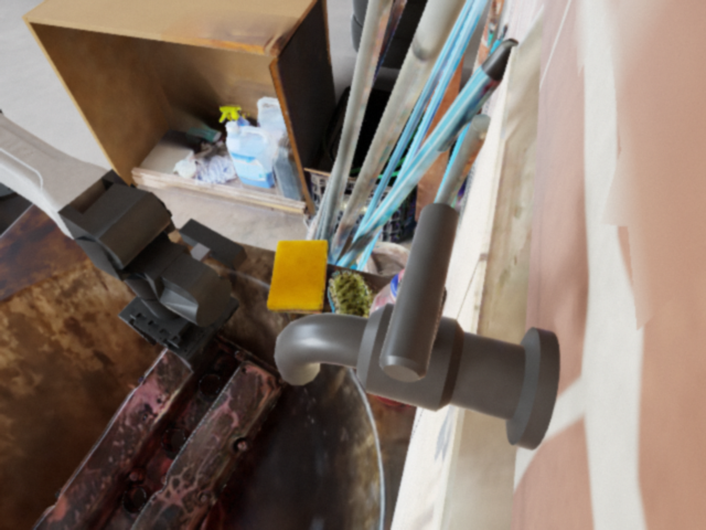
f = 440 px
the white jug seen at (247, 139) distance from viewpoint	171.9 cm
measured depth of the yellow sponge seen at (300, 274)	60.7 cm
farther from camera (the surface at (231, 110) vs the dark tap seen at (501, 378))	the surface at (231, 110)
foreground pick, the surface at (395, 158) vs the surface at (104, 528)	the surface at (104, 528)
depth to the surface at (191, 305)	45.2 cm
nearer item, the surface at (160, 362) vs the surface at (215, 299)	the surface at (215, 299)
